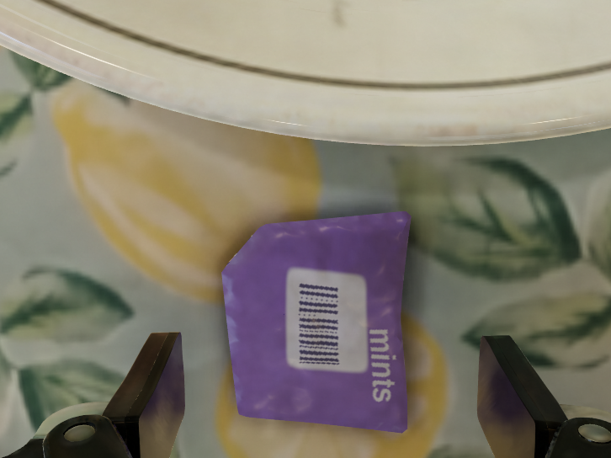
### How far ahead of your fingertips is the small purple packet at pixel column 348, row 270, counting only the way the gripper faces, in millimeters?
About 27mm

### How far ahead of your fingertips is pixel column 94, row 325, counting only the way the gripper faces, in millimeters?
About 34mm

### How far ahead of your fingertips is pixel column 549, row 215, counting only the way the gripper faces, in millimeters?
About 37mm

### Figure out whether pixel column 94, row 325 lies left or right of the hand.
Left

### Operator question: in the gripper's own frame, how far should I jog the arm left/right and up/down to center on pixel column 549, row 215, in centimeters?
Right: 6.6cm / up: 2.7cm

